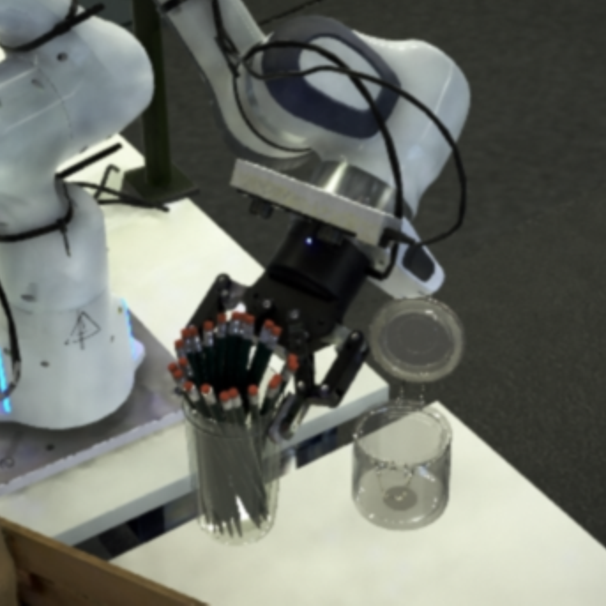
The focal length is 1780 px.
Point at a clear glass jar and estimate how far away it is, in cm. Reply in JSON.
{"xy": [400, 483], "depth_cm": 169.1}
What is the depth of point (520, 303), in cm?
318.2
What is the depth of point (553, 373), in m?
3.027
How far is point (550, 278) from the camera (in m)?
3.237
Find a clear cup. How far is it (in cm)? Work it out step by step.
Location: (227, 462)
Endpoints: (191, 472), (280, 467)
Span in the image = √((280 - 191)² + (472 - 467)²) = 89 px
Actual span ≈ 7.0 cm
Distance = focal length × actual span / span in the image = 1780 × 7.0 / 89 = 140.0 cm
